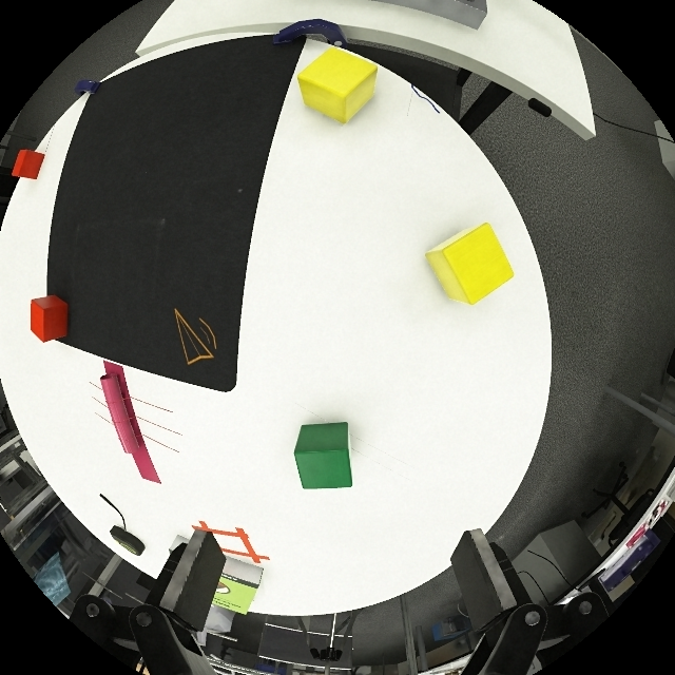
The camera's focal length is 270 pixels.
The estimated depth of the green cube at (312, 451) from the camera is 8.6 inches.
The red cube at (44, 329) is at a depth of 8.0 inches.
The camera sees the blue clamp at (330, 35) at a depth of 6.2 inches.
